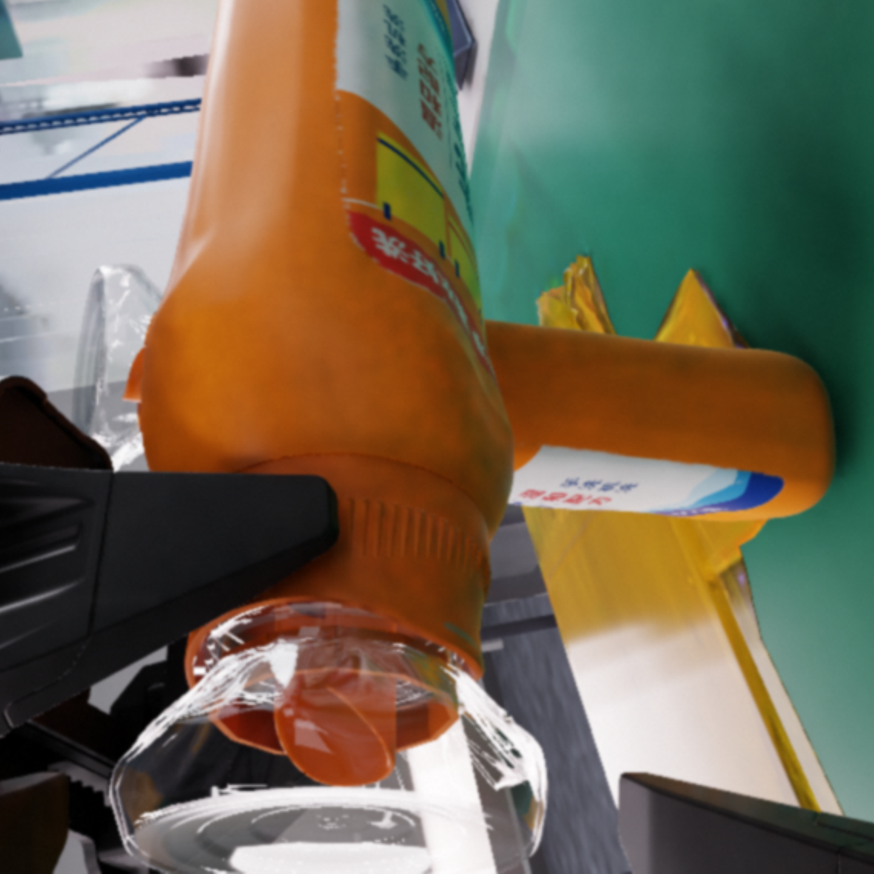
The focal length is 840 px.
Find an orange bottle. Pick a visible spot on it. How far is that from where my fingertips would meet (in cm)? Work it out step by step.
Where the fingertips would meet: pixel (343, 796), depth ≈ 13.1 cm
Orange bottle: pixel (670, 418), depth ≈ 29.6 cm
Ahead = object depth − fingertip depth = 29.6 − 13.1 = 16.5 cm
Right of the fingertips ≈ 11.3 cm
Down from the fingertips ≈ -5.2 cm
Distance = √(ahead² + right² + down²) = √(16.5² + 11.3² + (-5.2)²) = 20.7 cm
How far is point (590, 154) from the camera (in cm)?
53.5
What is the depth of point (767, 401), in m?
0.318
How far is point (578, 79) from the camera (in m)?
0.536
